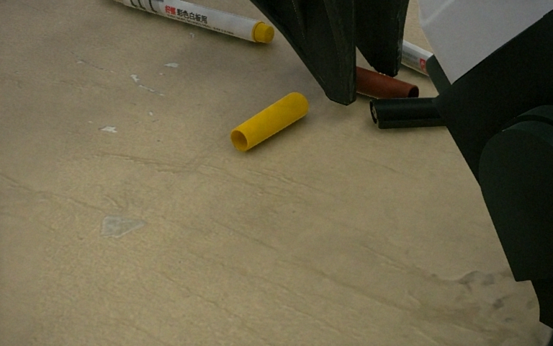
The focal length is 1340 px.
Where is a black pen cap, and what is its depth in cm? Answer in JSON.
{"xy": [405, 118], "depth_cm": 59.7}
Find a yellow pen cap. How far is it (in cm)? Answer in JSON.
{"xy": [255, 134], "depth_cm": 58.5}
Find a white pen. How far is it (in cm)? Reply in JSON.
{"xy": [255, 31], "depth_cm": 68.2}
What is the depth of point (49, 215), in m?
0.549
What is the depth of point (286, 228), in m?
0.532
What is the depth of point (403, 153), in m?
0.581
